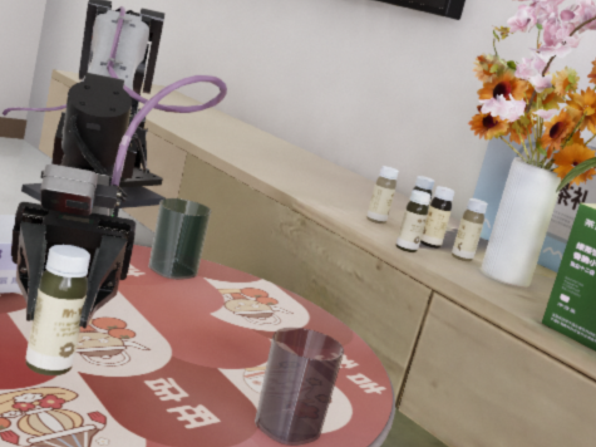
Say whether the white vase at (522, 186) is located less than 2.3 meters from the camera that shot this.
Yes.

is the small bottle at (64, 279) closer than 1 meter to the camera
Yes.

Can you tell if point (403, 87) is more than 1 meter away from the camera?
Yes.

What's the camera's distance to point (99, 275)? No need to be exact.
~0.8 meters.

Work out whether point (404, 30) or point (565, 369) is the more distant one.
Point (404, 30).

